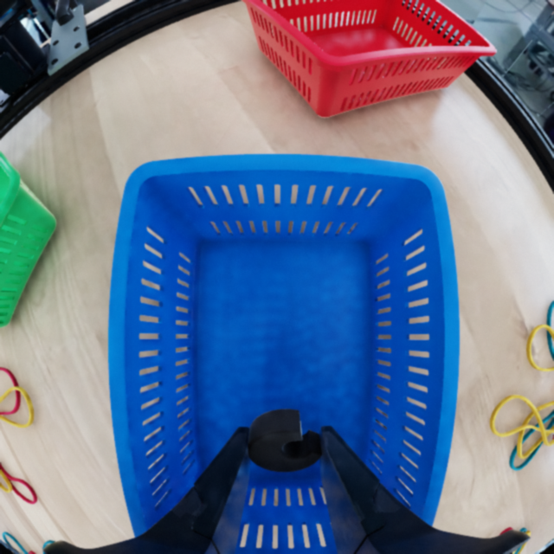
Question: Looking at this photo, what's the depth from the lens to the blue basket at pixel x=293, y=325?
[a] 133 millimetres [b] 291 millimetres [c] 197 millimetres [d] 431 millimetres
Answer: [a] 133 millimetres

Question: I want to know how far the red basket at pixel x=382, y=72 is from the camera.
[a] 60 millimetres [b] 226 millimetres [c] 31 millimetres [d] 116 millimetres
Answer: [d] 116 millimetres

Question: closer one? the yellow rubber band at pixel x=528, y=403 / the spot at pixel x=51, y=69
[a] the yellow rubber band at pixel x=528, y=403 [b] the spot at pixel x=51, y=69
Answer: [a] the yellow rubber band at pixel x=528, y=403

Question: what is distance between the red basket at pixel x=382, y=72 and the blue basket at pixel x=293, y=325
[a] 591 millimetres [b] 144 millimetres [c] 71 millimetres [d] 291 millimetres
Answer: [b] 144 millimetres

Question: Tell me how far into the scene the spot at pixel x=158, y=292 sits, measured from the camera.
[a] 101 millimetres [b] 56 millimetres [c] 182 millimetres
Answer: [a] 101 millimetres

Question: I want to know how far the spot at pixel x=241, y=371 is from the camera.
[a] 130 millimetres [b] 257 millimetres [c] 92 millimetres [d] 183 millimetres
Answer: [a] 130 millimetres

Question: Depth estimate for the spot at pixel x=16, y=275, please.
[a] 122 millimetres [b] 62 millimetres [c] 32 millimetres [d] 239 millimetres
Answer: [a] 122 millimetres

